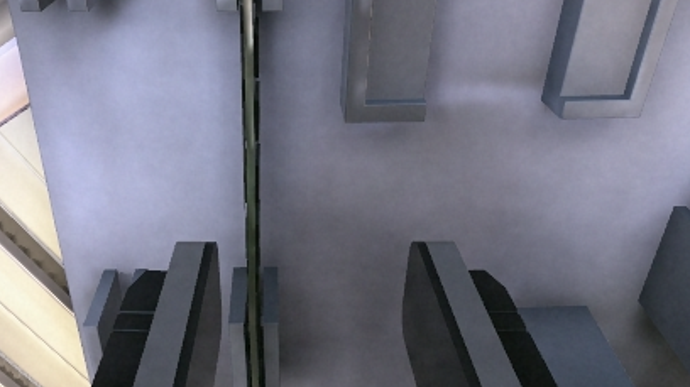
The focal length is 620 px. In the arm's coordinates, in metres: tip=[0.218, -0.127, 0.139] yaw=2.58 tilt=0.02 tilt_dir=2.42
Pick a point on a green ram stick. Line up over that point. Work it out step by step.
Green ram stick: pixel (249, 5)
Where the gripper would land: (299, 162)
Offset right in the picture: about -0.011 m
Offset up in the picture: about 0.045 m
Picture right, in the arm's axes = (cos(yaw), sin(yaw)) = (cos(2.58), sin(2.58)) = (-0.846, 0.533)
Picture up, in the arm's axes = (-sin(yaw), cos(yaw)) = (-0.533, -0.846)
Move = offset right * picture right + offset up * picture up = -0.011 * (-0.846, 0.533) + 0.045 * (-0.533, -0.846) = (-0.015, -0.044) m
Target = tip + move = (0.218, -0.127) + (-0.015, -0.044) = (0.203, -0.171) m
Length of the move = sqrt((-0.015)^2 + (-0.044)^2) = 0.046 m
Lined up before the move (within 0.02 m)? 0.046 >= 0.02, so no
